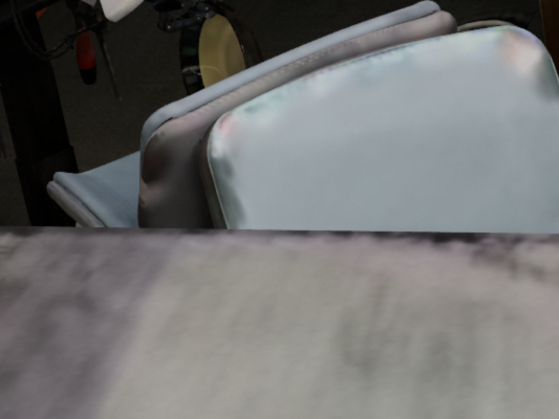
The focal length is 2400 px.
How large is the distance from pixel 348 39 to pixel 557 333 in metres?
0.871

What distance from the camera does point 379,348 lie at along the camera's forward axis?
233.9cm

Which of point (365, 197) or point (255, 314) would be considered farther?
point (365, 197)

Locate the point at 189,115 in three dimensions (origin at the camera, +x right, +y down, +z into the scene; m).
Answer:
(-0.113, -0.117, 3.007)

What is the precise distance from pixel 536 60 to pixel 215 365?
2.758ft

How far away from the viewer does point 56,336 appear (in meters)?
2.475

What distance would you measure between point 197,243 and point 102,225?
775 mm

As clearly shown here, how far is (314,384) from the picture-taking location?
7.566 feet

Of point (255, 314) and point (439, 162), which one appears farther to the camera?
point (439, 162)

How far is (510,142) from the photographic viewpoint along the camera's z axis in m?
3.056

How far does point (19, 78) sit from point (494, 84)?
1010 millimetres

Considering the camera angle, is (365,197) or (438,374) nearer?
(438,374)

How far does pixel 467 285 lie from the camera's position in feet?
7.898

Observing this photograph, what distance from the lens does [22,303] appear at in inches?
100.24

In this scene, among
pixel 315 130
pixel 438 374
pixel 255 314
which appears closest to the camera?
pixel 438 374

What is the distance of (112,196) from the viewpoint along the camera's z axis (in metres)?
3.426

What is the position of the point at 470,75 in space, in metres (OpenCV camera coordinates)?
(0.241, -0.169, 3.033)

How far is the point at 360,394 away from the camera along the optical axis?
2277mm

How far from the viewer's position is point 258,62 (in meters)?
3.373

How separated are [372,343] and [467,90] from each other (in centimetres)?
75.5

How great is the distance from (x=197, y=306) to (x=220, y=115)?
0.585m

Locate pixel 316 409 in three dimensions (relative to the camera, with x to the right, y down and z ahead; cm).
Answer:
(3.5, 18.9, 227.0)

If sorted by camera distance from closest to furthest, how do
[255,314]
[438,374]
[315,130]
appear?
[438,374], [255,314], [315,130]
